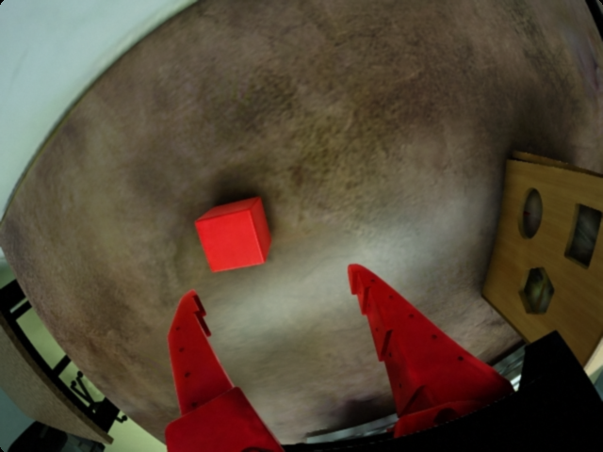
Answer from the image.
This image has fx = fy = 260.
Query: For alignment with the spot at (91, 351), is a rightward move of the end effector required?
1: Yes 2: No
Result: 2
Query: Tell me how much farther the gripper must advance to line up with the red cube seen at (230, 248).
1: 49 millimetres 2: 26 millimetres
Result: 1
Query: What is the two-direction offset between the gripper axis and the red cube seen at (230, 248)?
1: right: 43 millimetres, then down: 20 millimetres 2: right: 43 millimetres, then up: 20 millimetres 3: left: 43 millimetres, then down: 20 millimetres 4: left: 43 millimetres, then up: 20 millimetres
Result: 3
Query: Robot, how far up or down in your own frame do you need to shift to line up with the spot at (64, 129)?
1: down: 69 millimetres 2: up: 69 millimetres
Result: 2
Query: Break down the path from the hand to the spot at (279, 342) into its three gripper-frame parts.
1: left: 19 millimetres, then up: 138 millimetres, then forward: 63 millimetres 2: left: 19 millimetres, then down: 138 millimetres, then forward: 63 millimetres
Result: 2
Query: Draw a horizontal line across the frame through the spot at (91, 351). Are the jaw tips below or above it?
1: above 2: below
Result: 1
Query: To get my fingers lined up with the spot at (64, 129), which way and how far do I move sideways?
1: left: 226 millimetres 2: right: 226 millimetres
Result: 1
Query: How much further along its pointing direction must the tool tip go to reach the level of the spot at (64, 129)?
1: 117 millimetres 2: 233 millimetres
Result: 1
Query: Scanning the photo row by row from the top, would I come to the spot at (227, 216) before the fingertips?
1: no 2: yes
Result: 2
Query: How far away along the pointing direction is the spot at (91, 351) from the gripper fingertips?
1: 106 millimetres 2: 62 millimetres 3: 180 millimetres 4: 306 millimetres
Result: 2
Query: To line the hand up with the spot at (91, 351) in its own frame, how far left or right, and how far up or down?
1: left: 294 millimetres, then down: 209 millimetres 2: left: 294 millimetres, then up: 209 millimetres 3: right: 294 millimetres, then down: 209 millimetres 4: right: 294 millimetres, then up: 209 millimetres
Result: 1
